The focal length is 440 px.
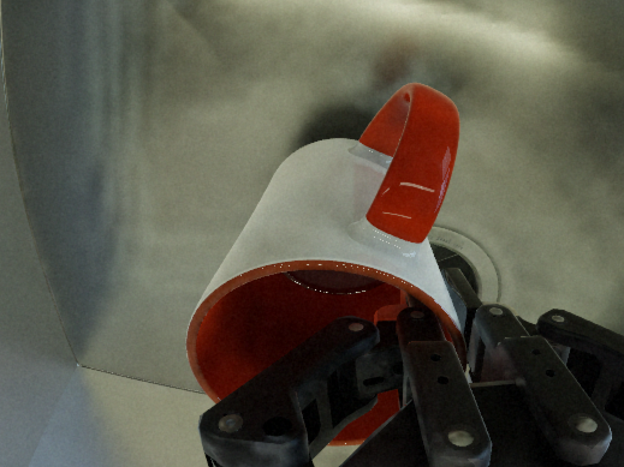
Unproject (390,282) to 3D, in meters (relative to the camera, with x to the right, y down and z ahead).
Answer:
(0.019, 0.012, 0.108)

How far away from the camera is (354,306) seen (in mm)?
206

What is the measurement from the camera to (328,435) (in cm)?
10.8

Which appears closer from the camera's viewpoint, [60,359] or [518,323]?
[518,323]

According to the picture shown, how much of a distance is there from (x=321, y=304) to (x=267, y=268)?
0.104 metres

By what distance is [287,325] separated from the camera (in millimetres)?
191

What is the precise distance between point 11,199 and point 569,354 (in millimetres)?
326

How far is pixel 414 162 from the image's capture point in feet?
0.362

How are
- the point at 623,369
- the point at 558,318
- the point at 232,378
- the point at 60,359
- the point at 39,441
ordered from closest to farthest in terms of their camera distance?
the point at 623,369
the point at 558,318
the point at 232,378
the point at 39,441
the point at 60,359

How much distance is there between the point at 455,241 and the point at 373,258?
0.168m

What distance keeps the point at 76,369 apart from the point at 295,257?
14.04 inches

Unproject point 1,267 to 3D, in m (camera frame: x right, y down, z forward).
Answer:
(-0.215, 0.014, 0.253)

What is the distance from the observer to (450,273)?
0.157 m

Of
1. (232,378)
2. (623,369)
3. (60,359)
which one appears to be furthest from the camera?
(60,359)

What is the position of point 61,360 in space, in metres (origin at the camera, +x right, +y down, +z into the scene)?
(-0.226, 0.102, 0.339)

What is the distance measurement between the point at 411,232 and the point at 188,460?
289 millimetres

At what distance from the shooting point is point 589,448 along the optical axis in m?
0.060

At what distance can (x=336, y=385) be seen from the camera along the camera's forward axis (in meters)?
0.127

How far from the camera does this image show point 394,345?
118 millimetres

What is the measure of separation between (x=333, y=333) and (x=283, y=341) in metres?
0.073

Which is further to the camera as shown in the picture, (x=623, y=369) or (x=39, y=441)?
(x=39, y=441)

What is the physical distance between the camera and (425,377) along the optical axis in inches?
3.38
